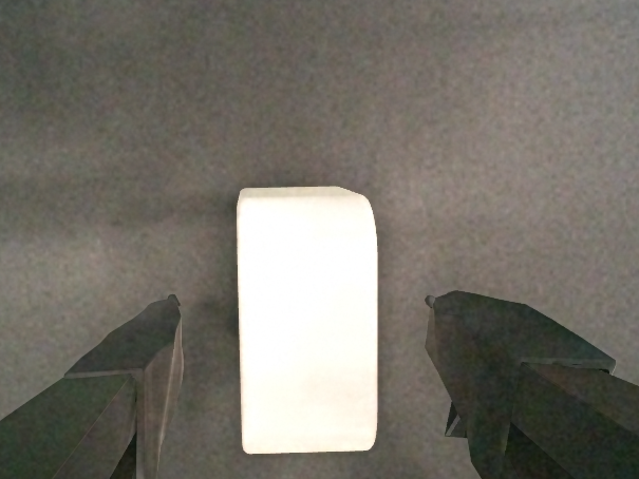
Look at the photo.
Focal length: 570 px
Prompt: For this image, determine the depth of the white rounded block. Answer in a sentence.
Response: The white rounded block appears at a camera distance of 84 mm.

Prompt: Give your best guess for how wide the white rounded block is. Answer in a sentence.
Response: The estimated width of the white rounded block is 20 mm.

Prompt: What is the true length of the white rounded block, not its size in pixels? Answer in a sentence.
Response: From one end to the other, the white rounded block is roughly 42 mm.

